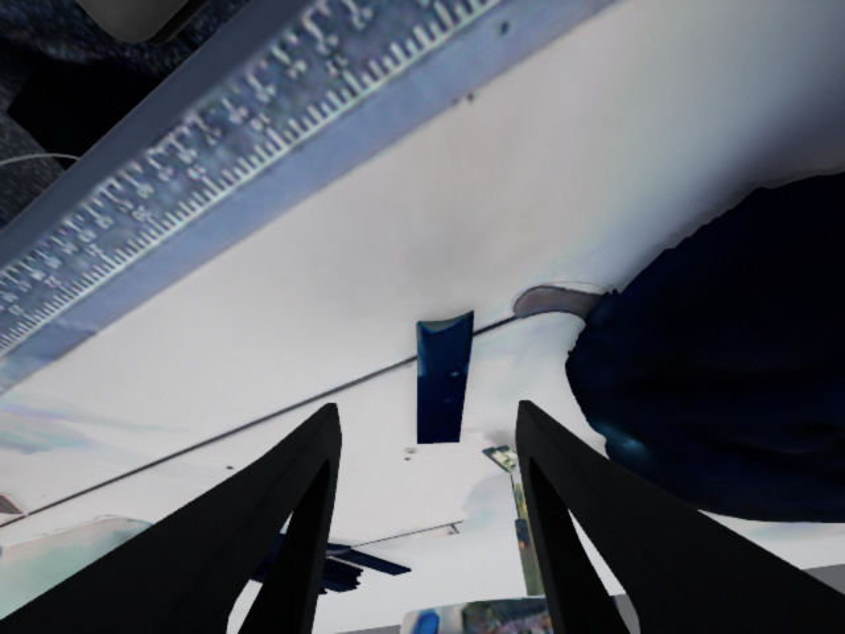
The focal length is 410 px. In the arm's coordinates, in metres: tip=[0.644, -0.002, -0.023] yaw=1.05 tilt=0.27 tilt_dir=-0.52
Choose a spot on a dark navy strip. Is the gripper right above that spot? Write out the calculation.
Dark navy strip: at (391, 568)
Where the gripper would land: (425, 291)
Gap right in the picture ≈ -0.038 m
Gap up in the picture ≈ -0.336 m
Picture right, in the arm's axes = (cos(yaw), sin(yaw)) = (cos(1.05), sin(1.05)) = (0.498, 0.867)
Picture up, in the arm's axes = (-sin(yaw), cos(yaw)) = (-0.867, 0.498)
Move = gap right × picture right + gap up × picture up = -0.038 × (0.498, 0.867) + (-0.336) × (-0.867, 0.498) = (0.272, -0.200) m
Target = tip + move = (0.644, -0.002) + (0.272, -0.200) = (0.916, -0.202) m
Length of the move = √(0.272² + (-0.200)²) = 0.338 m
Lined up (within 0.02 m)? 0.338 ≥ 0.02, so no
